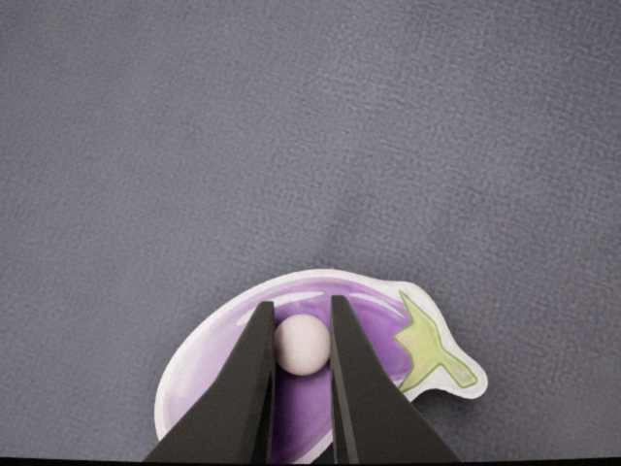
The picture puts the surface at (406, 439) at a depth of 0.090 m.
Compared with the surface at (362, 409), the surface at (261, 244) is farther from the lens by 0.100 m.
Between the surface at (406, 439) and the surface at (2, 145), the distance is 0.172 m.
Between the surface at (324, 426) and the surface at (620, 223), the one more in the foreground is the surface at (324, 426).
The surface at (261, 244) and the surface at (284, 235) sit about 0.008 m from each other.
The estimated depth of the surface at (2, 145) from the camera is 0.206 m.
